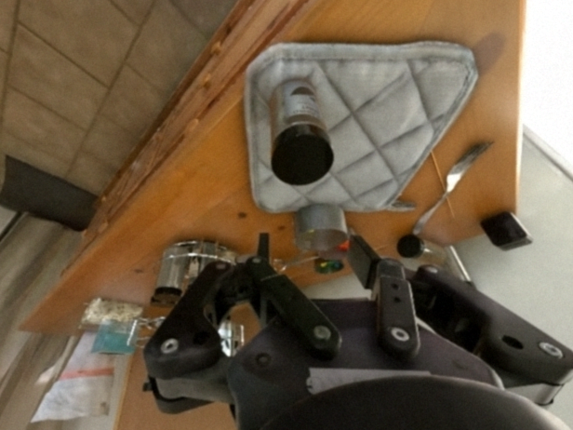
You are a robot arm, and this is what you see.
- Can you estimate how far the silver spice stand at <186, 245> is from the grey pot holder at <400, 116>, in cm?
= 38.2
- Determine the distance from the clear box at <124, 311> to the spot at <101, 241>. Answer in cm.
= 39.8
- The large steel measuring cup at <333, 231> to the glass jar at <292, 108>, how far, in cm?
= 25.4
- How far is the silver spice stand at <186, 245> from me, looking through this camera, in cm?
= 41.0
- How far does the spot at <105, 106> sit from the spot at <228, 257>, in cm?
= 115.0
- how far away is the grey pot holder at <400, 116> from the camera in this shot
Answer in cm.
= 24.1
- If you measured from the camera, would the spot at <434, 327> or the large steel measuring cup at <333, 231> be closer?
= spot at <434, 327>
